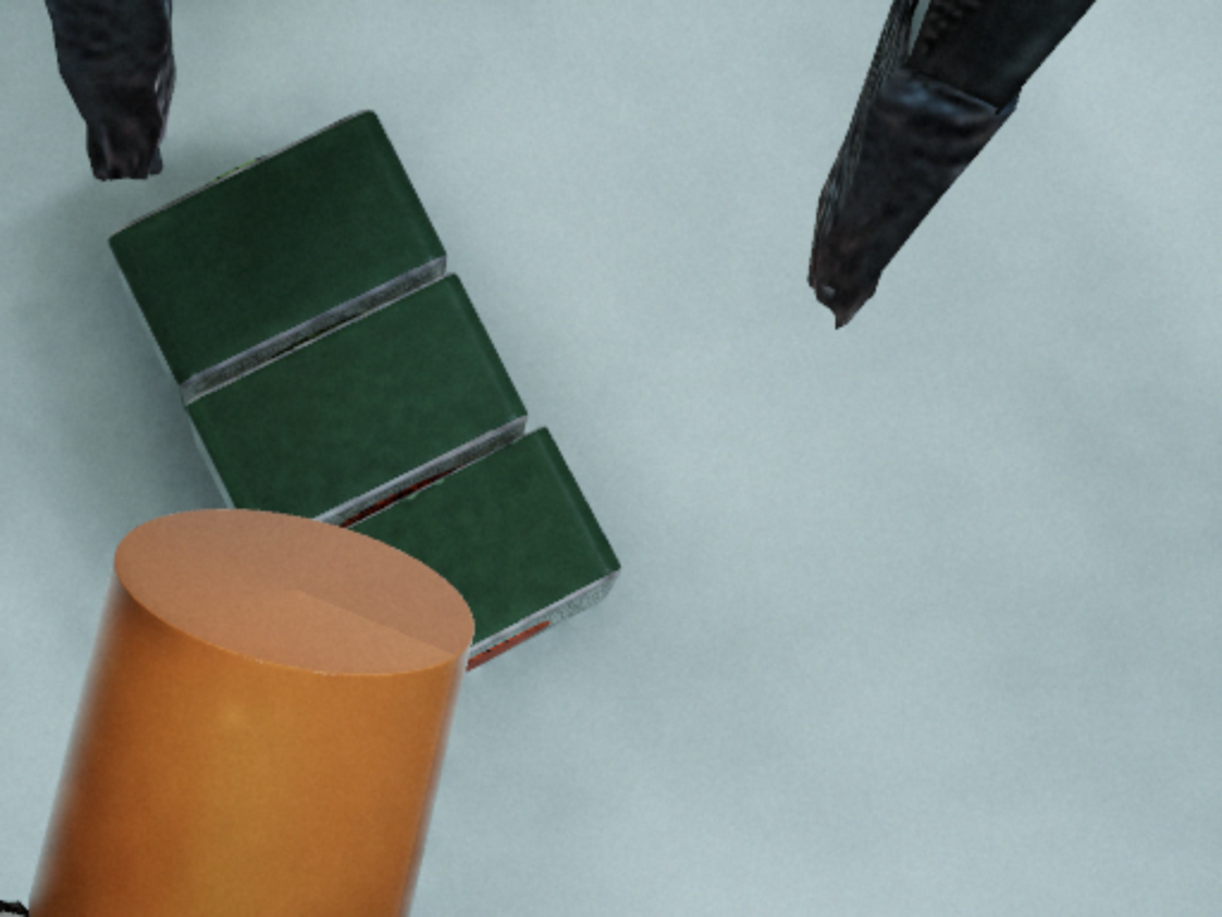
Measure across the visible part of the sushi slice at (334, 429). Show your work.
Physical size ≈ 3.8 cm
Edges: (217, 488), (496, 348)
Size in the image = sqrt((496 - 217)^2 + (488 - 348)^2) = 312 px
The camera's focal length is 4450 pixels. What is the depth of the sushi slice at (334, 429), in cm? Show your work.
Distance = focal length * physical size / size in the image = 4450 * 3.8 / 312 = 54.2 cm
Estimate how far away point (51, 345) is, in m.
0.583
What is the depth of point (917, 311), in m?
0.591
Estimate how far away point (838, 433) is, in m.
0.588
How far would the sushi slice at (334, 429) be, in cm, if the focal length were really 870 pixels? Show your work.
Distance = focal length * physical size / size in the image = 870 * 3.8 / 312 = 10.6 cm
